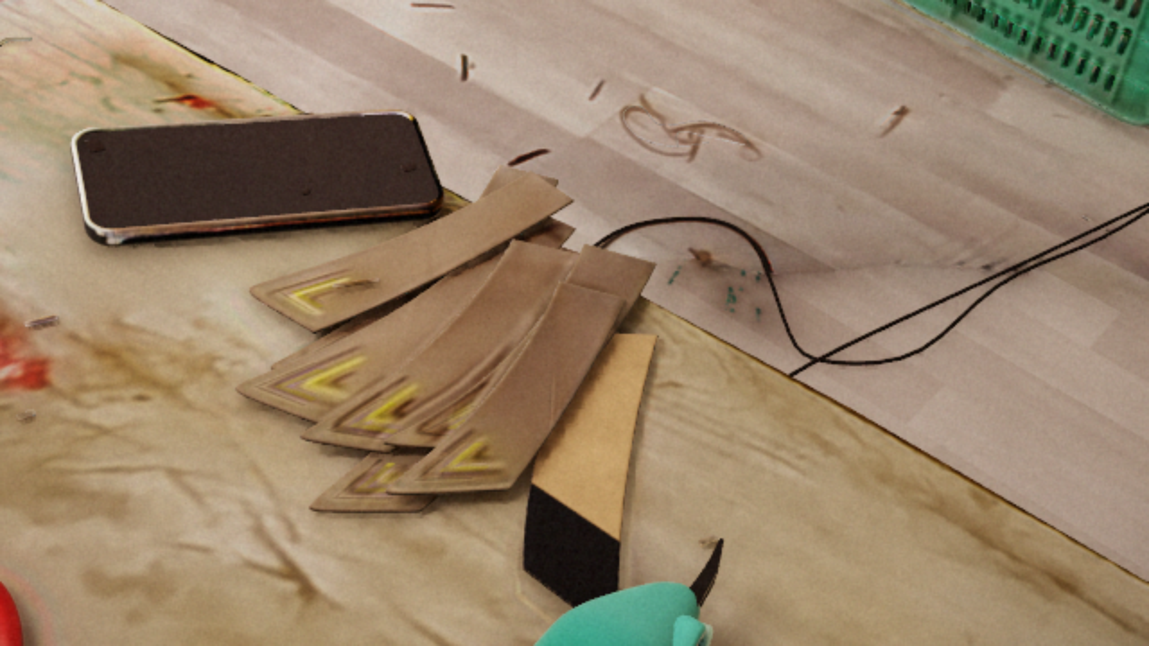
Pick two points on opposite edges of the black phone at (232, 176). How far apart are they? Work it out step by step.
Actual size: about 16.3 cm
Opposite edges: (77, 189), (432, 161)
Size in the image = sqrt((432 - 77)^2 + (189 - 161)^2) = 356 px
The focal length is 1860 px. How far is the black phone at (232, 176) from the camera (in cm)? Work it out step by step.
Depth = focal length * actual size / size in the image = 1860 * 16.3 / 356 = 85.2 cm
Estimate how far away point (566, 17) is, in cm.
192.2
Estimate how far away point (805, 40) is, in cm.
194.0
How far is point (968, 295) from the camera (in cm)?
167.3
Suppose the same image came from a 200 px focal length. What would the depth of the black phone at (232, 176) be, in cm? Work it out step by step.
Depth = focal length * actual size / size in the image = 200 * 16.3 / 356 = 9.2 cm
